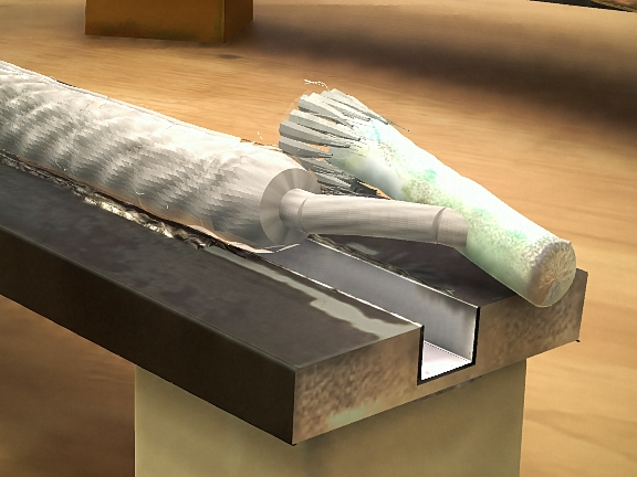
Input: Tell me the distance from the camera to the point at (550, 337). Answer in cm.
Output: 35.2
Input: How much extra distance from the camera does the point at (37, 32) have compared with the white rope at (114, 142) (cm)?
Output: 40.0
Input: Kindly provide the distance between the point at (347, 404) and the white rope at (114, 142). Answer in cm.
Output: 8.9
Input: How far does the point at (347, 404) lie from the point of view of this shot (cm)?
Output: 32.2
